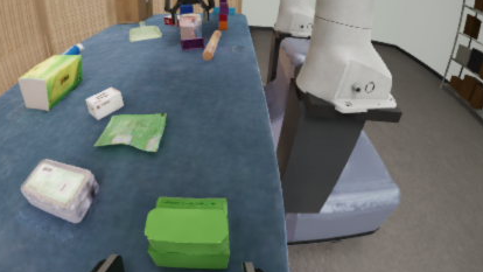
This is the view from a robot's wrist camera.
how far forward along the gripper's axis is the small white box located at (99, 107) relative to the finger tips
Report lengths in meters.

0.210 m.

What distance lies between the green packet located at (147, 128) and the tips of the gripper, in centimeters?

22.8 cm.

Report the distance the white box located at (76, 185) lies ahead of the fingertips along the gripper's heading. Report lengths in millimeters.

69 mm.

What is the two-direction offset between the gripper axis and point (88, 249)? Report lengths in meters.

Left 0.102 m / down 0.023 m.

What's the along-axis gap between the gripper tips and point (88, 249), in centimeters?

3.9 cm.

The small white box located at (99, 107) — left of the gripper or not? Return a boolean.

True

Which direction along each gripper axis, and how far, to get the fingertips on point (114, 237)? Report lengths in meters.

Left 0.076 m / down 0.011 m / forward 0.054 m.

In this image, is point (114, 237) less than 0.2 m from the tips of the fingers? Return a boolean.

True

